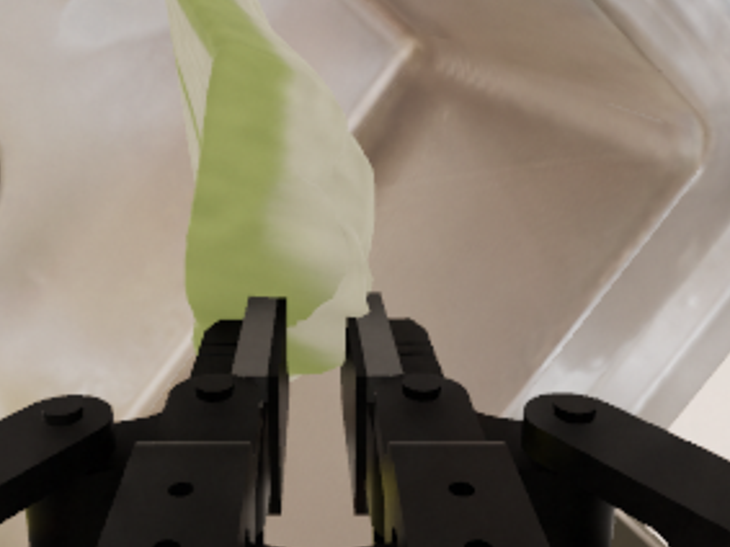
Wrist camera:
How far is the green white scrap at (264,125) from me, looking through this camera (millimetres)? 149 millimeters
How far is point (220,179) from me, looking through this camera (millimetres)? 146 millimeters
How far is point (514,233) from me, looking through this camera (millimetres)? 387 millimeters
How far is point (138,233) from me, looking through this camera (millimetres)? 503 millimeters
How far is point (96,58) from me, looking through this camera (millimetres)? 459 millimeters
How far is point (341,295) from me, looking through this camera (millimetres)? 144 millimeters
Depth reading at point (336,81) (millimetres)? 510 millimeters
